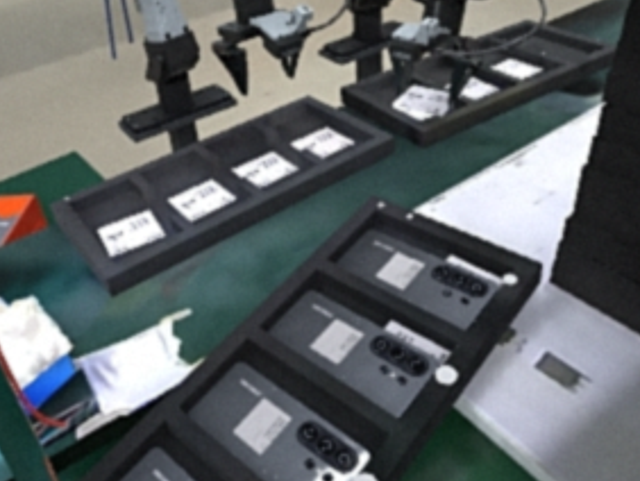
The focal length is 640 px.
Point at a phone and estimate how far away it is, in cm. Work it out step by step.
Location: (305, 468)
Edge pixels: (252, 471), (306, 408)
Size in the image = sqrt((306 - 252)^2 + (471 - 408)^2) = 83 px
Physical size: about 7.4 cm
Depth = focal length * physical size / size in the image = 640 * 7.4 / 83 = 57.1 cm
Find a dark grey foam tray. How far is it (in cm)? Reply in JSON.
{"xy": [287, 130], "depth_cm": 109.2}
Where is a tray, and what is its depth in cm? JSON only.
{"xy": [373, 432], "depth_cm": 57.8}
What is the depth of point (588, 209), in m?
0.64
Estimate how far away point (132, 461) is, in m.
0.59
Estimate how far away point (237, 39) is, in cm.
87.4
